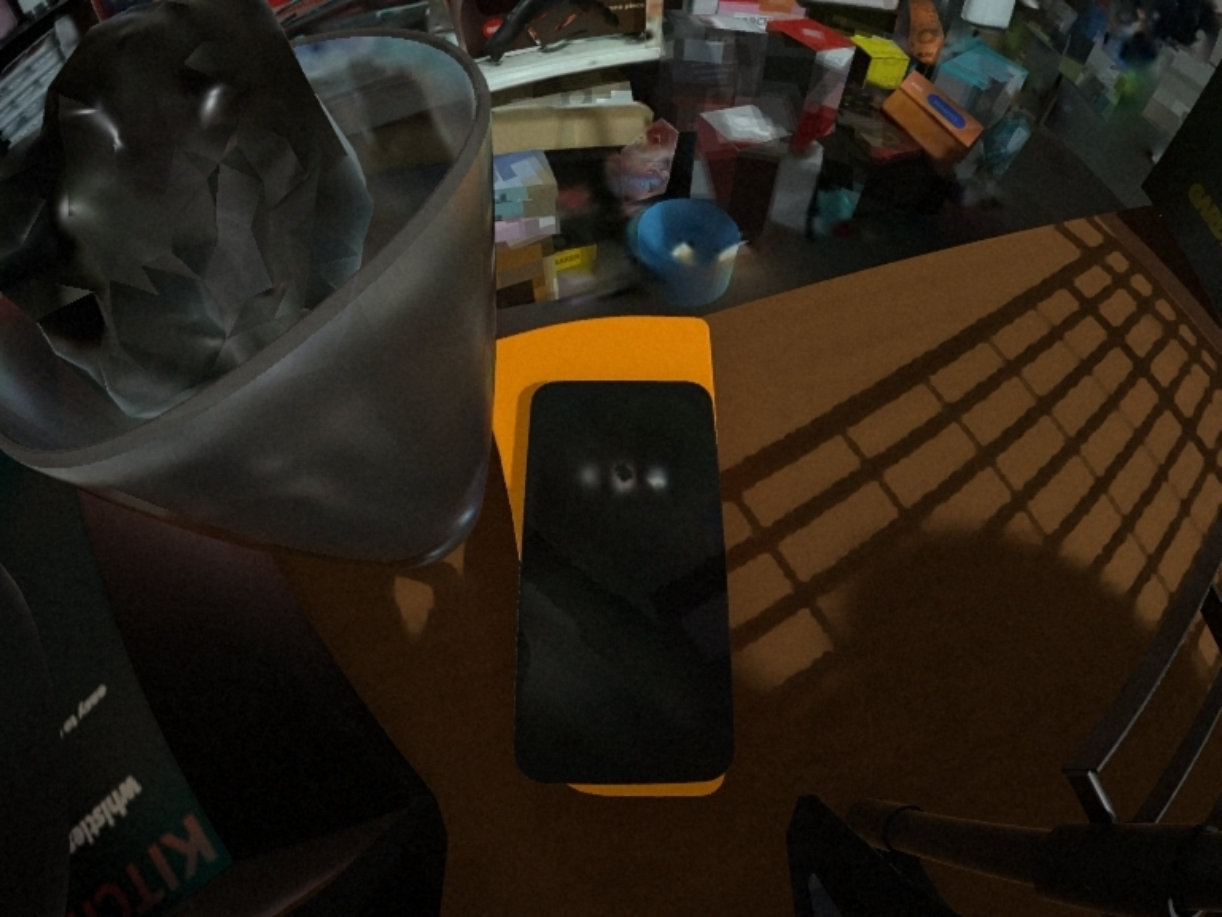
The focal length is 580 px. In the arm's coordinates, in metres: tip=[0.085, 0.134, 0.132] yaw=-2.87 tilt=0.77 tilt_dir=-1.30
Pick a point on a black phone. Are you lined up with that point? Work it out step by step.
Black phone: at (651, 631)
Going straight down, the gripper lands at: (615, 781)
Error right in the picture ≈ 0.013 m
Error up in the picture ≈ 0.049 m
Picture right, in the arm's axes = (cos(yaw), sin(yaw)) = (cos(-2.87), sin(-2.87)) = (-0.963, -0.268)
Picture up, in the arm's axes = (-sin(yaw), cos(yaw)) = (0.268, -0.963)
Move = error right · picture right + error up · picture up = 0.013 · (-0.963, -0.268) + 0.049 · (0.268, -0.963) = (0.001, -0.051) m
New position = tip + move = (0.085, 0.134) + (0.001, -0.051) = (0.086, 0.083) m
Length of the move = √(0.001² + (-0.051)²) = 0.051 m
Lined up (within 0.02 m)? 0.051 ≥ 0.02, so no
